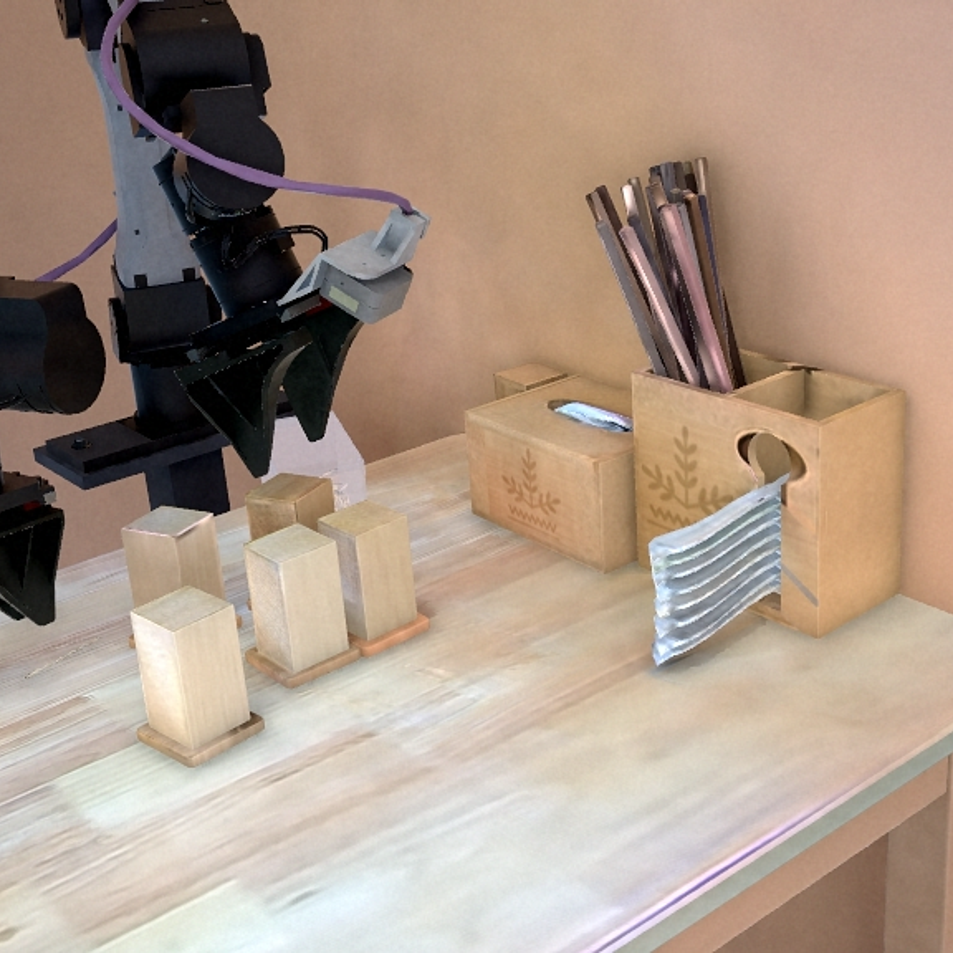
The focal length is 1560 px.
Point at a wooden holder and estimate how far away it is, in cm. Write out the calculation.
Location: (205, 656)
Opposite edges: (178, 589), (204, 744)
Size in pixels = sqrt((204 - 178)**2 + (744 - 589)**2) = 157 px
Physical size ~ 9.2 cm
Depth = focal length * physical size / size in pixels = 1560 * 9.2 / 157 = 91.4 cm
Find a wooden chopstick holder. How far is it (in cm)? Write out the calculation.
Location: (862, 462)
Opposite edges: (635, 488), (901, 498)
Size in pixels = sqrt((901 - 635)**2 + (498 - 488)**2) = 266 px
Physical size ~ 18.4 cm
Depth = focal length * physical size / size in pixels = 1560 * 18.4 / 266 = 107.9 cm
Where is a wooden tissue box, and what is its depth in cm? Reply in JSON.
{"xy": [533, 470], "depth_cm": 113.2}
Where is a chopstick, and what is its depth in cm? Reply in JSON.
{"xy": [679, 343], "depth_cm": 100.4}
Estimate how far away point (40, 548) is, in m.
0.97
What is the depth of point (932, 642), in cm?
99.3
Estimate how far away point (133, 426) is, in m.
1.36
